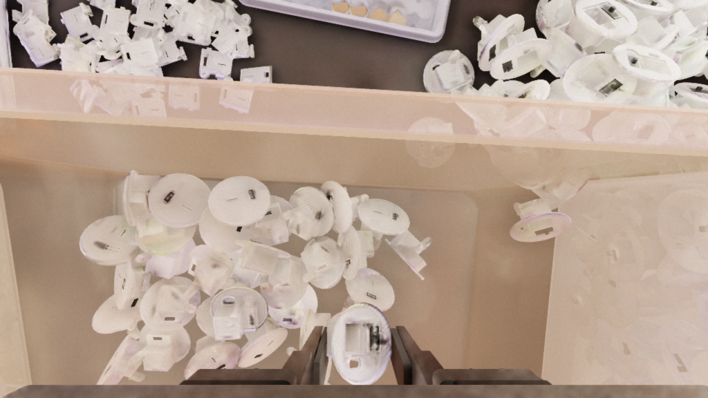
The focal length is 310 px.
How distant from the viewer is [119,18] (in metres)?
0.19

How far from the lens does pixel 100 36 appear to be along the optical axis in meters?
0.19

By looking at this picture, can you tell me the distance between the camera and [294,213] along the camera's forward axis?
0.18 m

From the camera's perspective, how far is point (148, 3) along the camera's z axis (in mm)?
191

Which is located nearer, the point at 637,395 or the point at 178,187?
the point at 637,395

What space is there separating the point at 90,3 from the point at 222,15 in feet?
0.28

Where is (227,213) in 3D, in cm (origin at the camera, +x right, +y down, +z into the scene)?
(-6.9, 0.8, 16.8)

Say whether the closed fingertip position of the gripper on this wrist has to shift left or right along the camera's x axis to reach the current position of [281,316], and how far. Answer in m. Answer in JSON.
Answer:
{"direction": "left", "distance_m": 0.050}

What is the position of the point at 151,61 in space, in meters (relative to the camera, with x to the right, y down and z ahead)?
(-0.122, -0.083, 0.185)

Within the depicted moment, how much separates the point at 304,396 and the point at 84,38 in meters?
0.25

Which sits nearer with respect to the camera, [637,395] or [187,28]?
[637,395]

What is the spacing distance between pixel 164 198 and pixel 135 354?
0.10 m

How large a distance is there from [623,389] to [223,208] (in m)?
0.17

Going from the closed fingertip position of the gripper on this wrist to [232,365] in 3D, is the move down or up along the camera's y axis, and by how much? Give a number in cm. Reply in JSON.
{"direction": "down", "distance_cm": 4.1}

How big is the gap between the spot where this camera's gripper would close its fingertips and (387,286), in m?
0.05

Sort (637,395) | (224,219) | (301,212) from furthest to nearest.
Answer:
(301,212), (224,219), (637,395)

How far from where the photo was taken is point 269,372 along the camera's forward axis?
7.8 centimetres

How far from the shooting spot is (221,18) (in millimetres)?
191

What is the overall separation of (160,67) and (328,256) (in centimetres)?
16.3

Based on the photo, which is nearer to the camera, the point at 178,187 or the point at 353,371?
the point at 353,371

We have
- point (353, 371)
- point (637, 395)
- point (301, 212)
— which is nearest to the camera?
point (637, 395)

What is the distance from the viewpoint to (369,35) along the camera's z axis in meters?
0.20

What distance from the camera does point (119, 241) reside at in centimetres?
18.3

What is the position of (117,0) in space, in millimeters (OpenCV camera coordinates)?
(-149, -126, 194)

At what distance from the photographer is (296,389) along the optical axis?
65 mm

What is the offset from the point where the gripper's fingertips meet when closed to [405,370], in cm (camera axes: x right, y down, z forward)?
(1.5, -0.9, -4.2)

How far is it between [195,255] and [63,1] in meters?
0.18
